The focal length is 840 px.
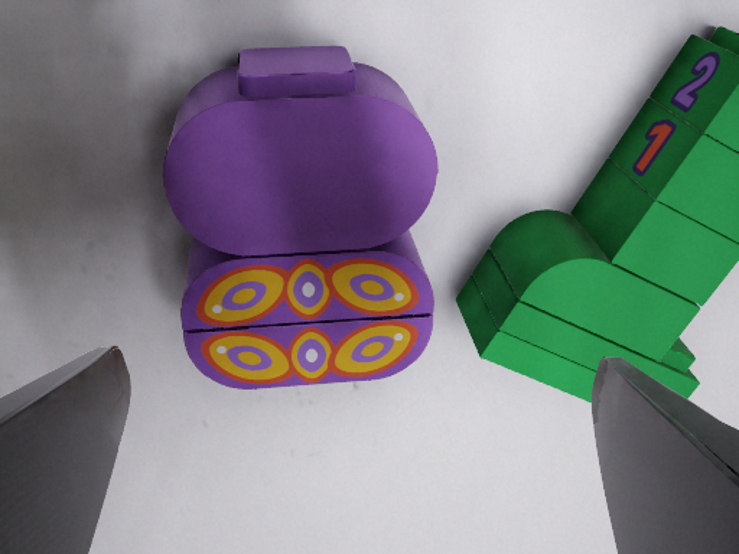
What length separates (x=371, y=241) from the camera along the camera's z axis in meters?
0.20

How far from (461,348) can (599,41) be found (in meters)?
0.10

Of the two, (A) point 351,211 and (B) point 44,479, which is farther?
(A) point 351,211

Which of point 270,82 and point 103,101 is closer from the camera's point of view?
point 270,82

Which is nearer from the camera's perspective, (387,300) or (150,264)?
(387,300)

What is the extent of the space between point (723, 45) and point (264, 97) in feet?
0.38

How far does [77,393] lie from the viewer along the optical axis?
127 mm

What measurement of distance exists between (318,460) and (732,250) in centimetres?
14.2

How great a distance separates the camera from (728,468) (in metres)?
0.10

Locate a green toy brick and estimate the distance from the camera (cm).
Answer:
(585, 283), 21.7 cm

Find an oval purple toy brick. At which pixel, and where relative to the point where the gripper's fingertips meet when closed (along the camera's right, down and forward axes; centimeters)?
(337, 176), offset (-0.5, -3.6, 5.1)

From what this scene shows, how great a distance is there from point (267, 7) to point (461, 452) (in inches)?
6.14

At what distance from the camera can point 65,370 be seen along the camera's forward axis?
0.13m

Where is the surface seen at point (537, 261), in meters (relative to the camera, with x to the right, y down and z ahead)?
(0.044, -0.004, 0.219)

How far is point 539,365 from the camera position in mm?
227

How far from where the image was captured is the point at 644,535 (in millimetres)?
122

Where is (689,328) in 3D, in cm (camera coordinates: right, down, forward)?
(10.2, 1.6, 26.8)

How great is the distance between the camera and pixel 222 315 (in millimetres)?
208

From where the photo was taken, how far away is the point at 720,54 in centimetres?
20.6
